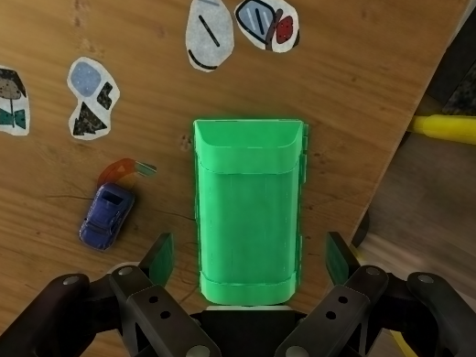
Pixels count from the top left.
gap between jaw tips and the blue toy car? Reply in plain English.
Distance from the fingertips to the blue toy car: 15.5 centimeters.
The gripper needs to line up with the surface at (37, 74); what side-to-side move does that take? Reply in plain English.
With respect to the gripper tips, the lateral displacement of the surface at (37, 74) is 19.0 centimeters left.
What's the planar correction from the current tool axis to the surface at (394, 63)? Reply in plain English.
For a straight-on approach to the surface at (394, 63), shift the end effector 12.8 centimeters right and 11.4 centimeters up.
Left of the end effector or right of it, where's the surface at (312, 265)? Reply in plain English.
With the gripper as reference, the surface at (312, 265) sits to the right.
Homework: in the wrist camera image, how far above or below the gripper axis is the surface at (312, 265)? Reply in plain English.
In end-effector coordinates, the vertical delta from the gripper's pointing axis to the surface at (312, 265) is 8.7 centimeters down.
